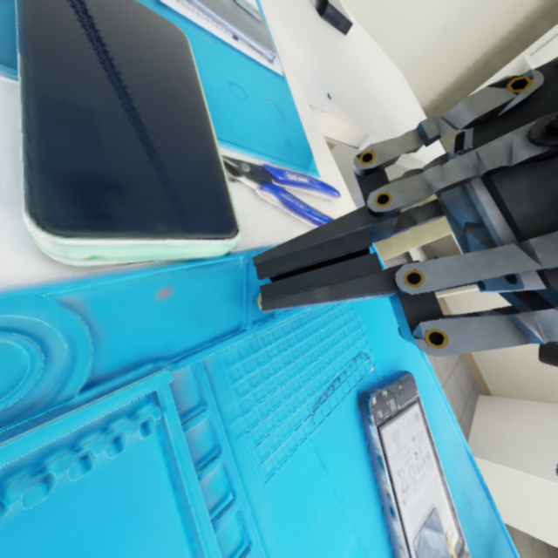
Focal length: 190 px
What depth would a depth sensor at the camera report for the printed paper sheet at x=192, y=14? 172 millimeters.
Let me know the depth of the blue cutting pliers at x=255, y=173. 150 millimeters.
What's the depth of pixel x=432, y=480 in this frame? 144 millimeters.
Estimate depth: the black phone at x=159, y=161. 91 millimeters.
